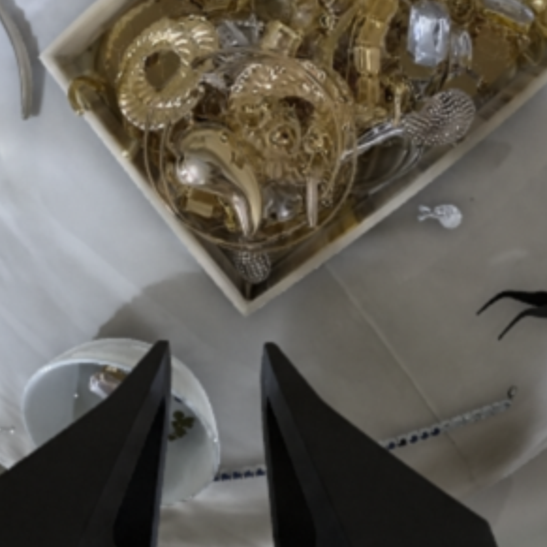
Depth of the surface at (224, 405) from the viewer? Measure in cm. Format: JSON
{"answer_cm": 18.0}
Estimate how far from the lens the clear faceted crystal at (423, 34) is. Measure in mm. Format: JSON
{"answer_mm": 112}
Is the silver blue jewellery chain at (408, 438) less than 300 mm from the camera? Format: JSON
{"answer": true}
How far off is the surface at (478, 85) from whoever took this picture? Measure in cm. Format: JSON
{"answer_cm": 12.9}
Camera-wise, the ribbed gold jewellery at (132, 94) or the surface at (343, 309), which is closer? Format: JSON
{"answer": "ribbed gold jewellery at (132, 94)"}
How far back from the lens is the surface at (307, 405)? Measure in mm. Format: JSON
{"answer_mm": 73}
